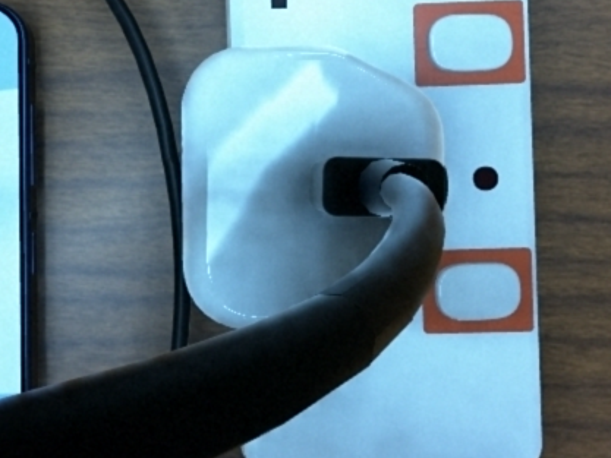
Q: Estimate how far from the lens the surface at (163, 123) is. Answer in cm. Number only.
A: 14.4
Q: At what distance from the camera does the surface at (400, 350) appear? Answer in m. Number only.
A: 0.146
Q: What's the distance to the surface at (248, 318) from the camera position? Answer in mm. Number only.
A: 112
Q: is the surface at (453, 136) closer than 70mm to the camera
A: nope
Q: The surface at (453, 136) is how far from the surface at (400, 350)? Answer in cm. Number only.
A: 4.6
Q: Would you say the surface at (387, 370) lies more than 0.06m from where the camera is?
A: yep
